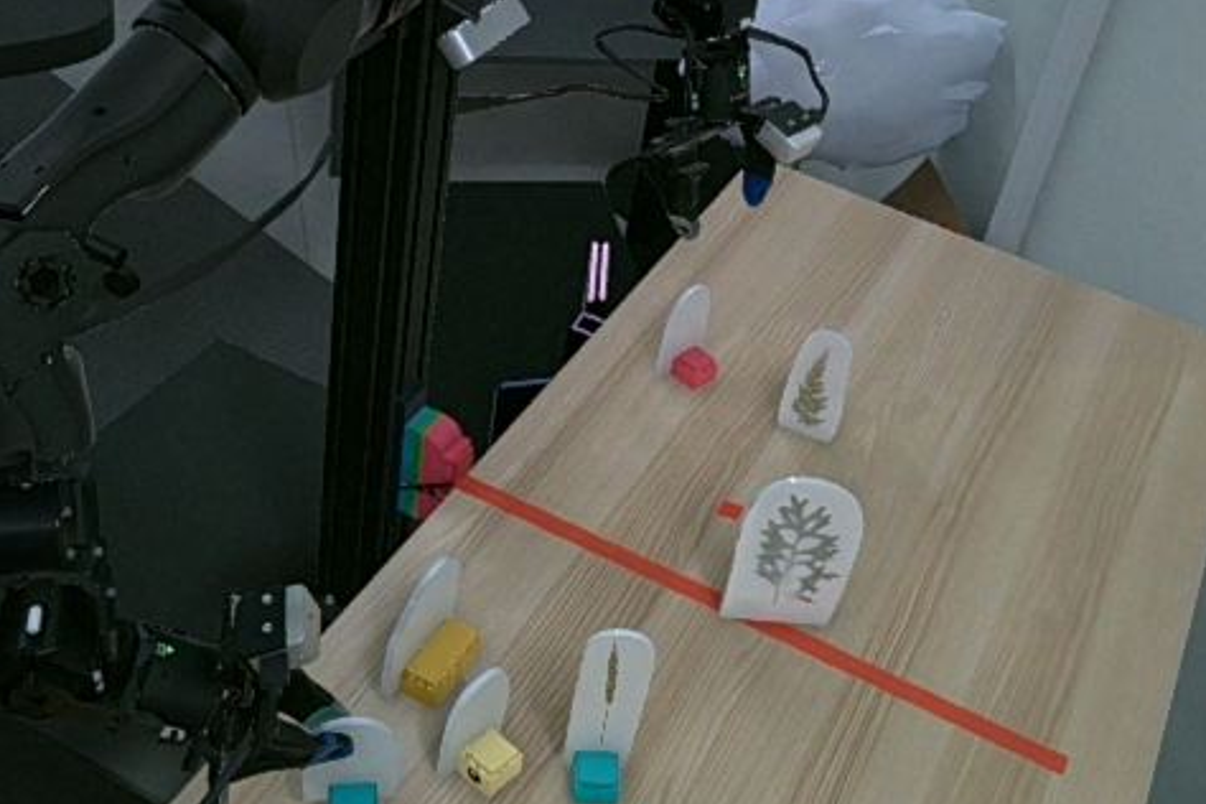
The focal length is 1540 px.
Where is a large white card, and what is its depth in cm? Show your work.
Pixel: (797, 543)
Edges: (738, 539), (852, 568)
Span in pixels = sqrt((852 - 738)**2 + (568 - 539)**2) = 118 px
True span ~ 9.7 cm
Depth = focal length * true span / span in pixels = 1540 * 9.7 / 118 = 126.6 cm
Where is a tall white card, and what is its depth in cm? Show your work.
Pixel: (599, 726)
Edges: (573, 709), (638, 725)
Span in pixels = sqrt((638 - 573)**2 + (725 - 709)**2) = 67 px
True span ~ 4.9 cm
Depth = focal length * true span / span in pixels = 1540 * 4.9 / 67 = 112.6 cm
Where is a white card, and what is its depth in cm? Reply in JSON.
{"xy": [433, 642], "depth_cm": 113.3}
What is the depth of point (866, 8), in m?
2.107
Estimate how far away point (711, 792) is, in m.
1.102
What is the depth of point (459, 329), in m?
2.455
